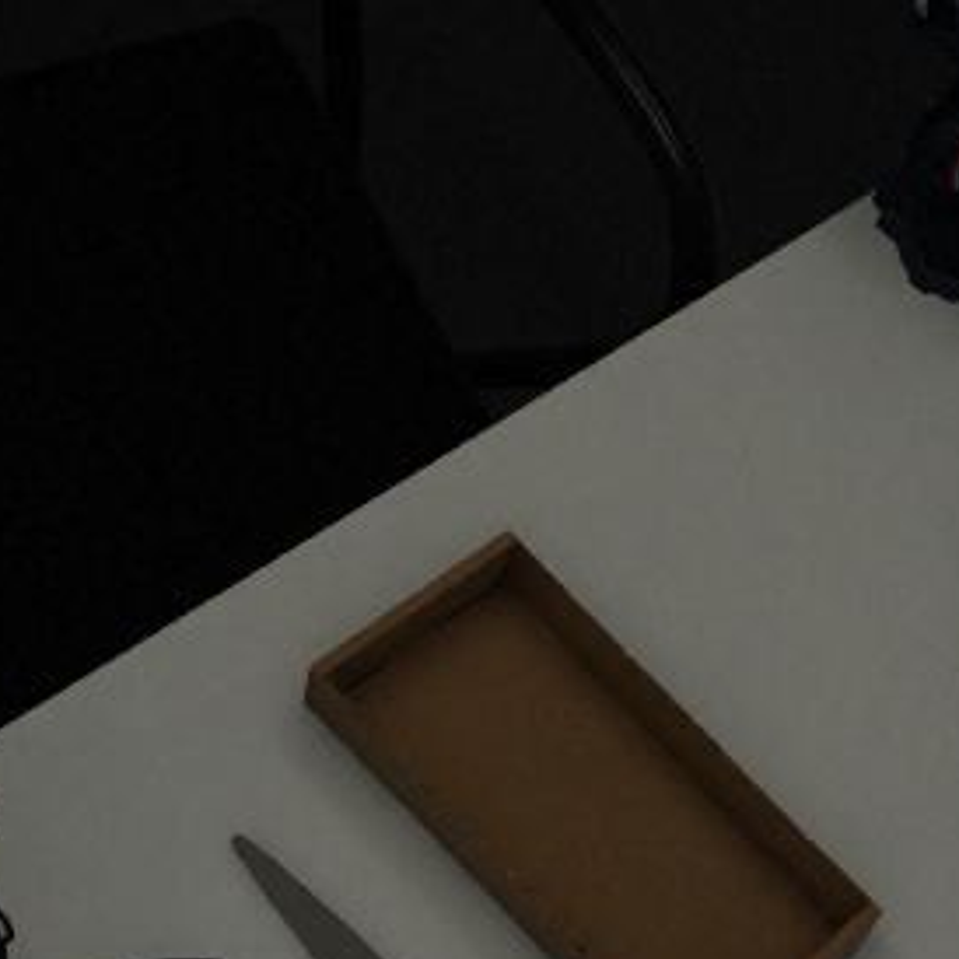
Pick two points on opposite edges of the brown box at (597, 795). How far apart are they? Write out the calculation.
Actual span: about 12.6 cm
Edges: (490, 898), (685, 712)
Span in the image = sqrt((685 - 490)^2 + (898 - 712)^2) = 269 px
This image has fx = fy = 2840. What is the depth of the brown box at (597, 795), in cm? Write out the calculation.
Depth = focal length * actual span / span in the image = 2840 * 12.6 / 269 = 133.0 cm
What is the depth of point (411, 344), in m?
1.737
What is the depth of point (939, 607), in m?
1.415
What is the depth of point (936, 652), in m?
1.401
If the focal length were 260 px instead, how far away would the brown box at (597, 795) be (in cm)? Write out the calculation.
Depth = focal length * actual span / span in the image = 260 * 12.6 / 269 = 12.2 cm
